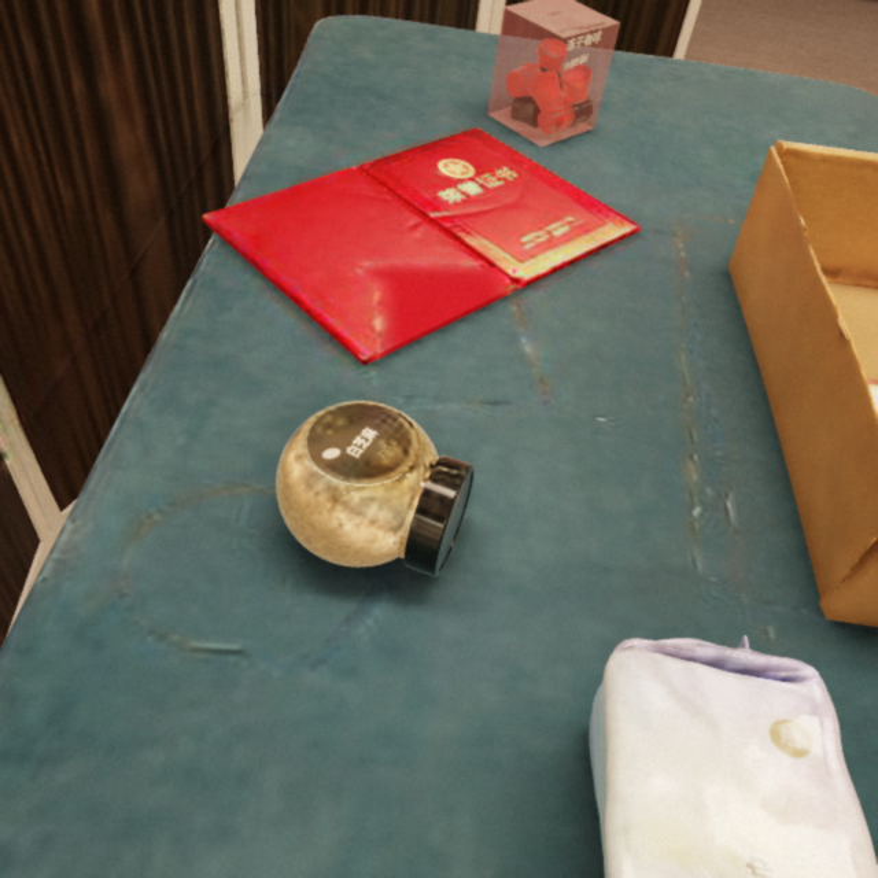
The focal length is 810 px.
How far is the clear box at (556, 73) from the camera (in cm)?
83.9
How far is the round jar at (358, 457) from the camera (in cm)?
44.7
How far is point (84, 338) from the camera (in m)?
1.140
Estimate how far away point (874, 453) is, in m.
0.426
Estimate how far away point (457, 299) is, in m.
0.633
